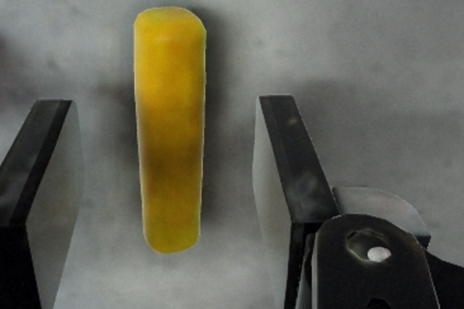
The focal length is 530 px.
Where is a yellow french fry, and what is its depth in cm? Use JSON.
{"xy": [162, 128], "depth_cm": 10.3}
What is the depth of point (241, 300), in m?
0.14
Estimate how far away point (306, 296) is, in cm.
6.2
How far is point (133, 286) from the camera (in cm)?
14.2
